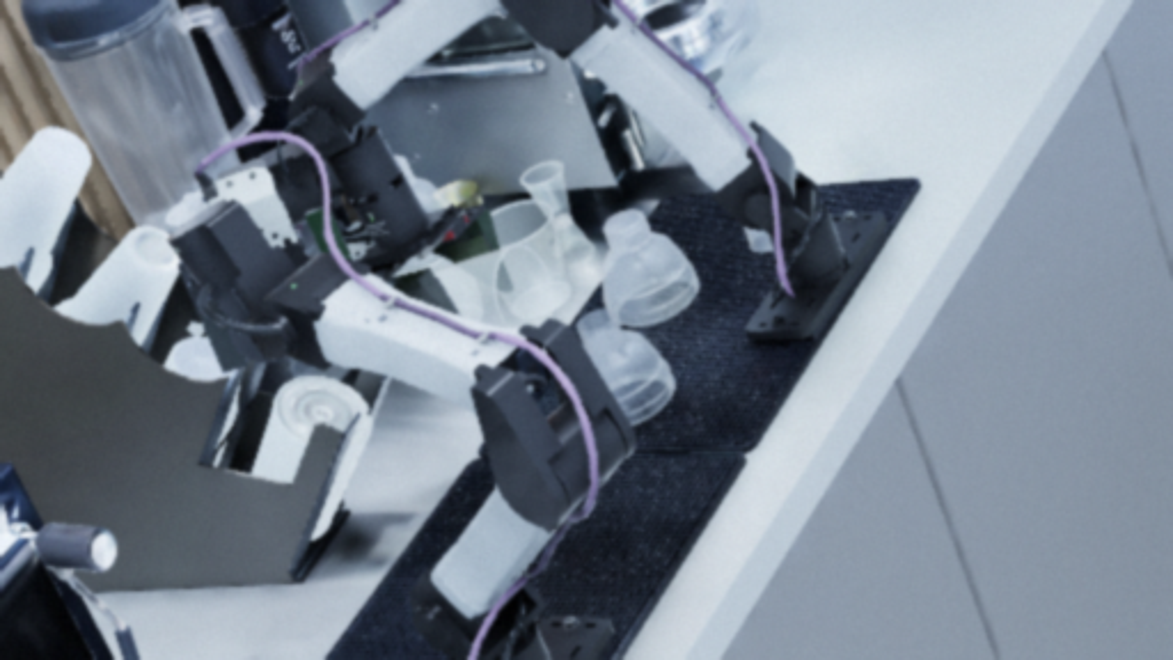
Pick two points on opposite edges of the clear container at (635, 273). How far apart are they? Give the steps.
Actual size ≈ 9.1 cm
Endpoints: (609, 247), (675, 313)
Apparent size = √((675 − 609)² + (313 − 247)²) = 93 px
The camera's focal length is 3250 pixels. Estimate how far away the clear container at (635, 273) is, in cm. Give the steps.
Depth = focal length × actual size ÷ apparent size = 3250 × 9.1 ÷ 93 = 318.0 cm
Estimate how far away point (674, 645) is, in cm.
270.8
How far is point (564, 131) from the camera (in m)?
3.365
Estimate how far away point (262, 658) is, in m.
2.914
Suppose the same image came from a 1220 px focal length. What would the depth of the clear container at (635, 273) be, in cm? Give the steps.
Depth = focal length × actual size ÷ apparent size = 1220 × 9.1 ÷ 93 = 119.4 cm
